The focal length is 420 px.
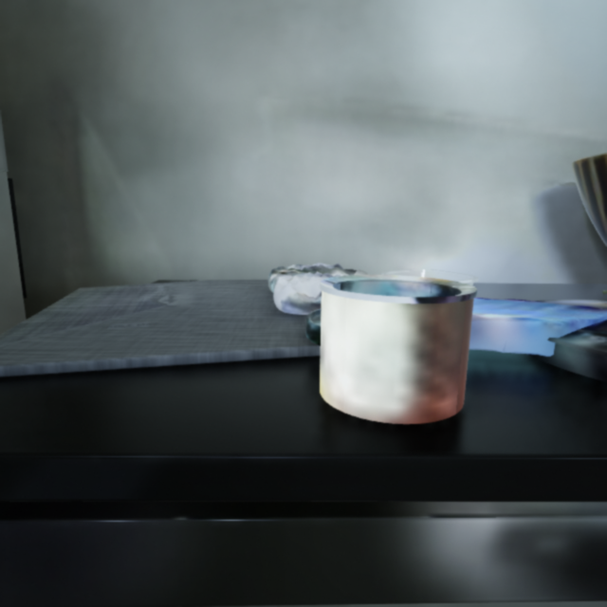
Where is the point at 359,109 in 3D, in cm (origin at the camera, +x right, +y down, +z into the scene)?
(8.4, -29.0, 62.3)

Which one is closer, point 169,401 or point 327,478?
point 327,478

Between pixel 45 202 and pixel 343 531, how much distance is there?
0.675 meters

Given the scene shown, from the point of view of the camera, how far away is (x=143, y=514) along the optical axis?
0.587ft

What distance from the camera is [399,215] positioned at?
0.654 m

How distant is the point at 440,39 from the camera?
23.84 inches

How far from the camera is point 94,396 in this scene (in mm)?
225

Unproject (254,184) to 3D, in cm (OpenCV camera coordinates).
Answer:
(-7.5, -18.4, 64.3)

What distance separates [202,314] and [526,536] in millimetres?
295

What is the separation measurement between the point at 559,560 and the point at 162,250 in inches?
24.25

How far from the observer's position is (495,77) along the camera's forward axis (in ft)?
2.021

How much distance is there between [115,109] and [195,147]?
0.422ft

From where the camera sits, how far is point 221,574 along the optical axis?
0.182 m

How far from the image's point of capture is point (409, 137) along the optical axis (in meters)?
0.631

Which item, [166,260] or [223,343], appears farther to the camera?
[166,260]

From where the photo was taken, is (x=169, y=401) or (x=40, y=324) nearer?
(x=169, y=401)

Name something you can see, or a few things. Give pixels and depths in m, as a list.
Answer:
- grey mat (133,336): 0.313 m
- blue cloth (542,323): 0.278 m

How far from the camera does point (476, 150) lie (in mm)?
636
